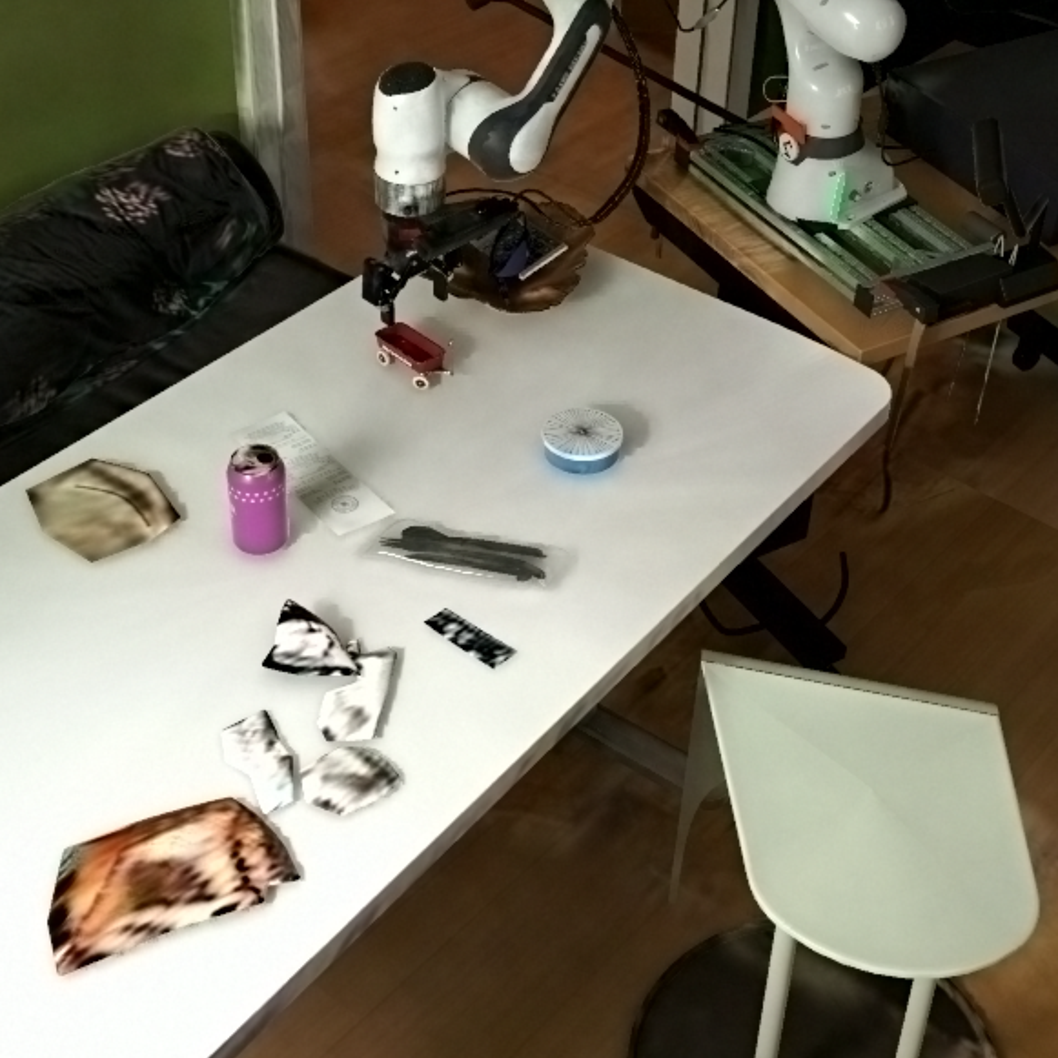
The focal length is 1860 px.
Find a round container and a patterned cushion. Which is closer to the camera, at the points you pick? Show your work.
Round container: pixel (589, 430), depth ≈ 237.4 cm
Patterned cushion: pixel (75, 299), depth ≈ 271.2 cm
Compare the depths: 237.4 < 271.2
Closer to the camera: round container
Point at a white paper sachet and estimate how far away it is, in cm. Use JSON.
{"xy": [274, 782], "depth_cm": 188.4}
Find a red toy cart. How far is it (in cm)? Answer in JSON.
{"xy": [408, 352], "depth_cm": 249.7}
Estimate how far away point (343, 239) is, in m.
4.157
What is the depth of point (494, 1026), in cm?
253.1
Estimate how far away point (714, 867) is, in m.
2.790
